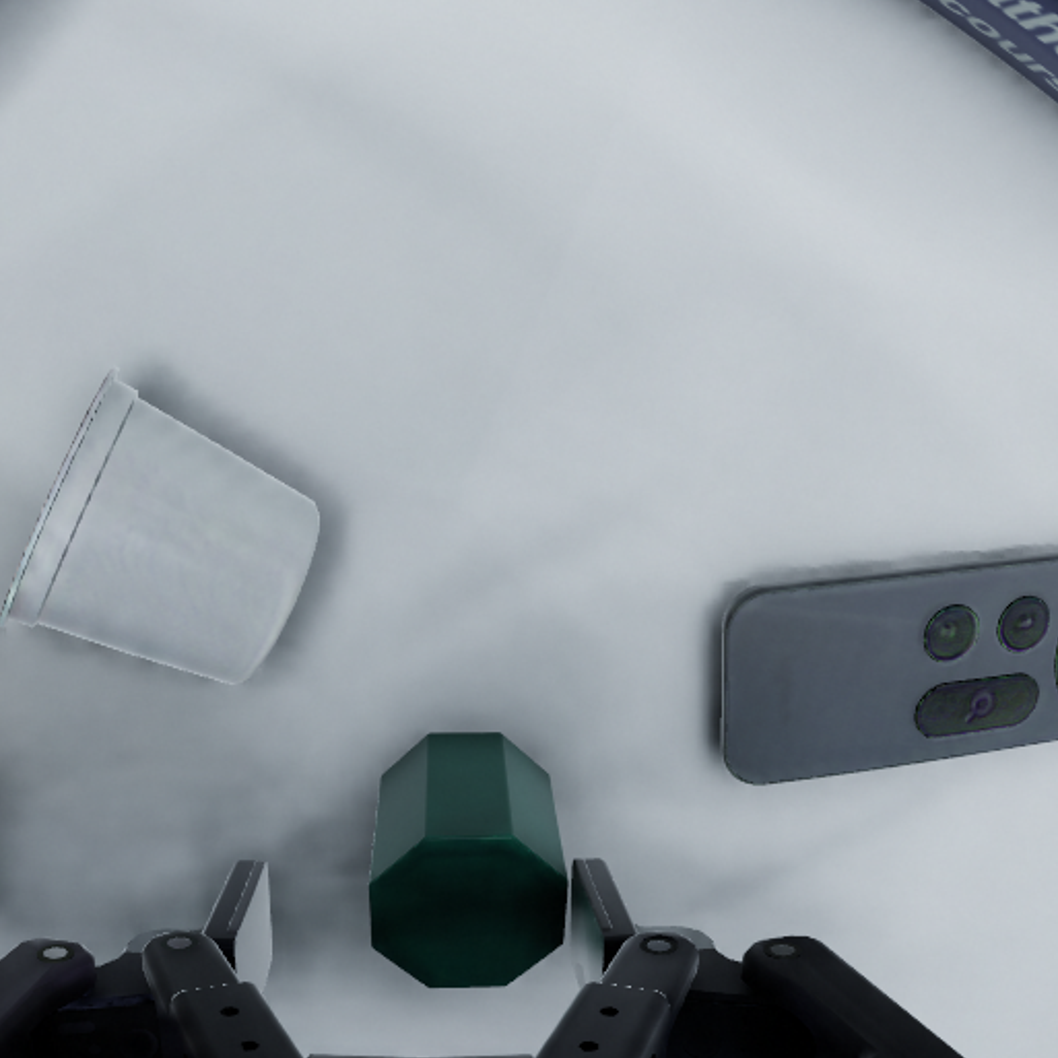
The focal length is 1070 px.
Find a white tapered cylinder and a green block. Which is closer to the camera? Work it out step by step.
White tapered cylinder: pixel (163, 512), depth ≈ 16.7 cm
Green block: pixel (452, 792), depth ≈ 20.2 cm
Depths: 16.7 < 20.2
Closer to the camera: white tapered cylinder
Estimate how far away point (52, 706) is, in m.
0.225
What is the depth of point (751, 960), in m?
0.146
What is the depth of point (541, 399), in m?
0.200
